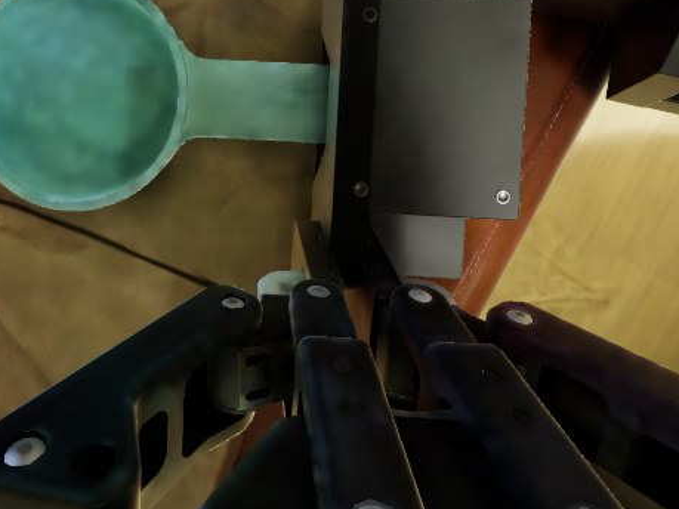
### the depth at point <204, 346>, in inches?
4.1

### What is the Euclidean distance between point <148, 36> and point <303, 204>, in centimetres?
7.6

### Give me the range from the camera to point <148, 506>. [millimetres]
104

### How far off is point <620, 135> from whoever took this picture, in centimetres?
36.4

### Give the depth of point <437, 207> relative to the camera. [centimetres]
14.7

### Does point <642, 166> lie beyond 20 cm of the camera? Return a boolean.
True

